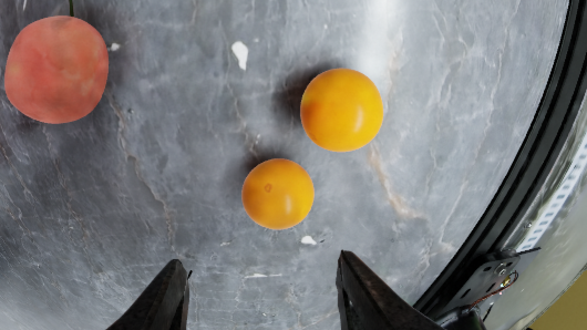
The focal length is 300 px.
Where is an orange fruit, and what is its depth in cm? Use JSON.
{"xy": [333, 123], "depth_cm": 10.2}
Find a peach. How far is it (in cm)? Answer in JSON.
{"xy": [70, 63], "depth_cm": 8.2}
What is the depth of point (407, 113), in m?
0.135
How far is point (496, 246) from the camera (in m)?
0.203
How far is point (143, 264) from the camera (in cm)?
18.2
